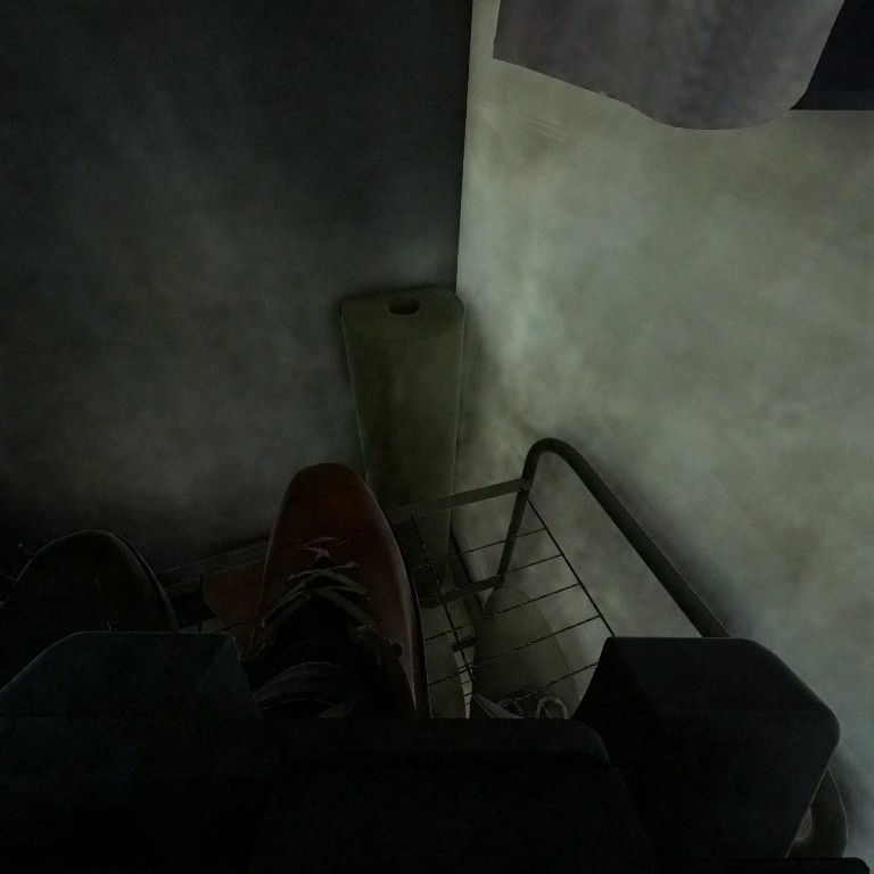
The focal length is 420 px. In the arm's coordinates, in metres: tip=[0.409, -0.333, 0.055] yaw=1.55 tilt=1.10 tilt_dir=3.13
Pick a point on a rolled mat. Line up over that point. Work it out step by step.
Rolled mat: at (420, 448)
Where the gripper would land: (418, 750)
Error right in the image ≈ -0.006 m
Error up in the image ≈ 0.339 m
Image right, in the arm's axes = (cos(yaw), sin(yaw)) = (cos(1.55), sin(1.55)) = (0.021, 1.000)
Image up, in the arm's axes = (-sin(yaw), cos(yaw)) = (-1.000, 0.021)
Move = error right × image right + error up × image up = -0.006 × (0.021, 1.000) + 0.339 × (-1.000, 0.021) = (-0.339, 0.001) m
Target = tip + move = (0.409, -0.333) + (-0.339, 0.001) = (0.070, -0.332) m
Length of the move = √((-0.339)² + 0.001²) = 0.339 m
Lined up before moving (within 0.02 m)? 0.339 ≥ 0.02, so no
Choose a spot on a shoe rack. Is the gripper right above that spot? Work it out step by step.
Shoe rack: at (672, 582)
Where the gripper would land: (418, 750)
Error right in the image ≈ 0.149 m
Error up in the image ≈ 0.079 m
Image right, in the arm's axes = (cos(yaw), sin(yaw)) = (cos(1.55), sin(1.55)) = (0.021, 1.000)
Image up, in the arm's axes = (-sin(yaw), cos(yaw)) = (-1.000, 0.021)
Move = error right × image right + error up × image up = 0.149 × (0.021, 1.000) + 0.079 × (-1.000, 0.021) = (-0.076, 0.151) m
Target = tip + move = (0.409, -0.333) + (-0.076, 0.151) = (0.333, -0.182) m
Length of the move = √((-0.076)² + 0.151²) = 0.169 m
Lined up (within 0.02 m)? 0.169 ≥ 0.02, so no
